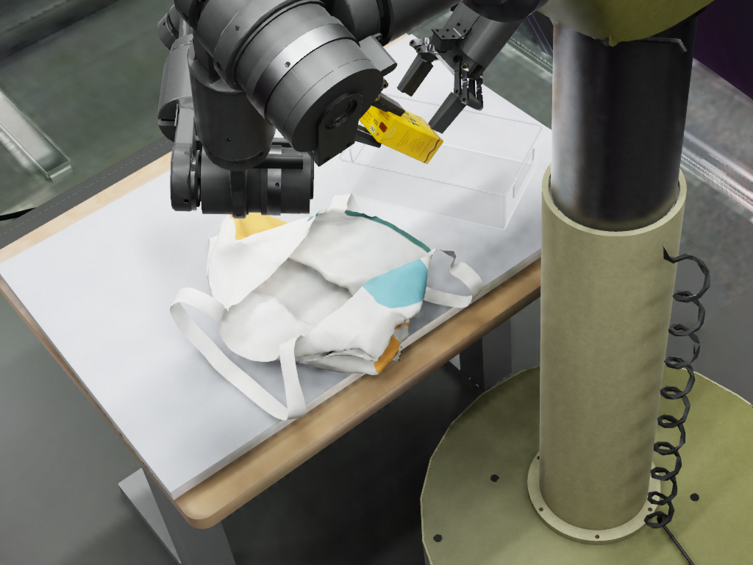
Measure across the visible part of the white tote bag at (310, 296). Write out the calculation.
Actual span ≈ 31.4 cm
Edges: (227, 380), (385, 221)
Span in pixels = √((385 - 227)² + (380 - 221)²) = 224 px
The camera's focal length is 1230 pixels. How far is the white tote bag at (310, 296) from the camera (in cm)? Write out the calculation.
Depth = focal length · actual span / span in pixels = 1230 · 31.4 / 224 = 172.4 cm
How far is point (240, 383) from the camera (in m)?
1.605
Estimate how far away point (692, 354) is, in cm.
238.9
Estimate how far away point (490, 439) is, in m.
1.870
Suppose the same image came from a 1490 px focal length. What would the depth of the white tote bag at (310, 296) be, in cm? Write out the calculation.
Depth = focal length · actual span / span in pixels = 1490 · 31.4 / 224 = 208.9 cm
